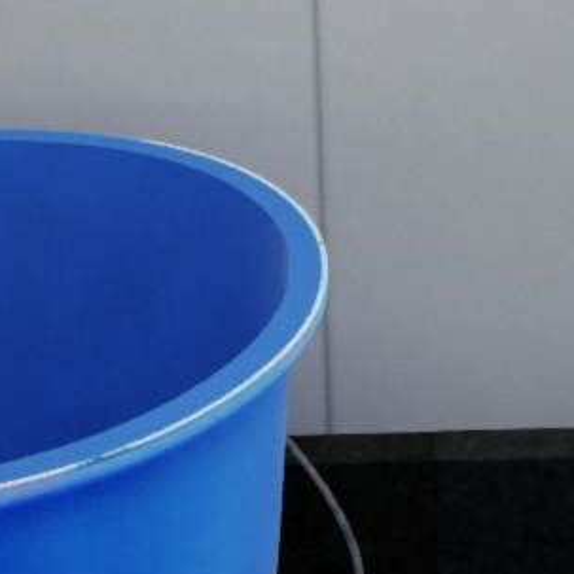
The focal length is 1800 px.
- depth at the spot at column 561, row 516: 33.3 inches
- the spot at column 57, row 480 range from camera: 19.7 inches
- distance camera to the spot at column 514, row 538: 33.6 inches
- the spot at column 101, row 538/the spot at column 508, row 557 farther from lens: the spot at column 508, row 557
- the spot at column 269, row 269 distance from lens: 25.8 inches
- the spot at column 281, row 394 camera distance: 23.7 inches
